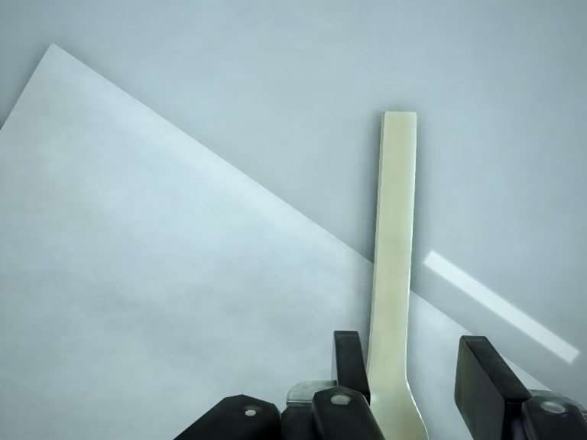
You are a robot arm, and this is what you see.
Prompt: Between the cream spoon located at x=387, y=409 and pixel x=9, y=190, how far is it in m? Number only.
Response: 0.156

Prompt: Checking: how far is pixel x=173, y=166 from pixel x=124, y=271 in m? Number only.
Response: 0.042

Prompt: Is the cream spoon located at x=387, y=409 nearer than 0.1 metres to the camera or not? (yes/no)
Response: No.

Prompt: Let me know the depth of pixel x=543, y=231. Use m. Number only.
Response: 0.198

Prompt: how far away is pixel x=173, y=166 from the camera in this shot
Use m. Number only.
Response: 0.192

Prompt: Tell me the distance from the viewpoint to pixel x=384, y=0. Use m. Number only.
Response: 0.184

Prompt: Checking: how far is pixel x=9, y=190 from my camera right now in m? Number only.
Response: 0.194

